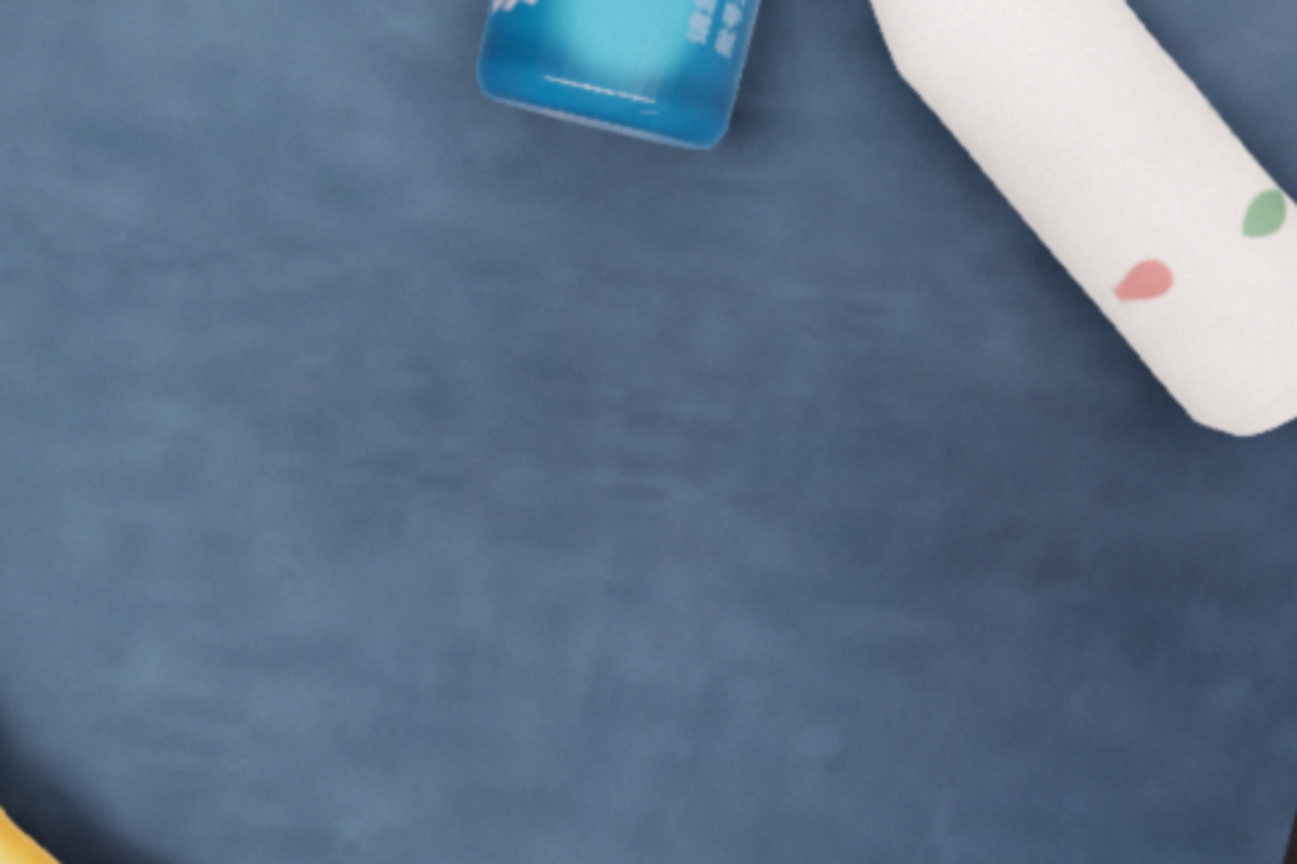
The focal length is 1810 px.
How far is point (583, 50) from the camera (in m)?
0.289
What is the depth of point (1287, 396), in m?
0.302
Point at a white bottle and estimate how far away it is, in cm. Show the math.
Position in the image: (1184, 283)
Endpoints: (1009, 200), (1174, 64)
Apparent size = √((1174 - 1009)² + (200 - 64)²) = 214 px
True size ≈ 3.5 cm
Depth = focal length · true size / apparent size = 1810 · 3.5 / 214 = 29.6 cm
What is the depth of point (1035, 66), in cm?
29.7
